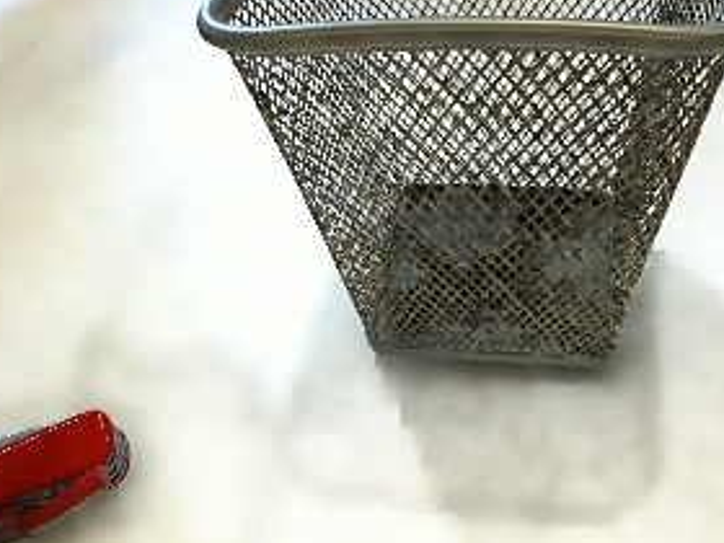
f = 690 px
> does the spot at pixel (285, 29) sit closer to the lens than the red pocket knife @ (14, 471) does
yes
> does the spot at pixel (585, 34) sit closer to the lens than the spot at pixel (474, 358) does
yes
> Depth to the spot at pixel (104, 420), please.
18.1 cm
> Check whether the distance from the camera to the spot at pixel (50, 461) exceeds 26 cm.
no
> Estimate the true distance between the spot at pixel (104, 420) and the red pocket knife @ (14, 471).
3.2 cm
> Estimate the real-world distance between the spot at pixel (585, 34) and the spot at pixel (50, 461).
16.9 cm
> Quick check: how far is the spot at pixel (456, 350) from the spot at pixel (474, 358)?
0.6 cm
